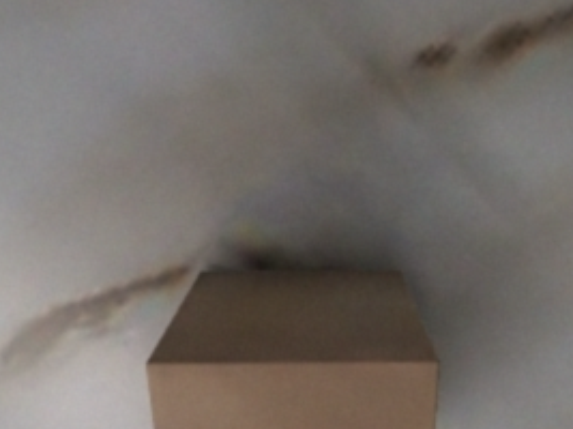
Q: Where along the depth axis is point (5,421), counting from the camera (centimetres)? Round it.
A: 18
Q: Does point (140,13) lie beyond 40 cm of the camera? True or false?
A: false
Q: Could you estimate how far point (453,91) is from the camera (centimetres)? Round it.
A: 16
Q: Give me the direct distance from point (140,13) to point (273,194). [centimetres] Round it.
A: 6
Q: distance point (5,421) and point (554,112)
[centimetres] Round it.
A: 19
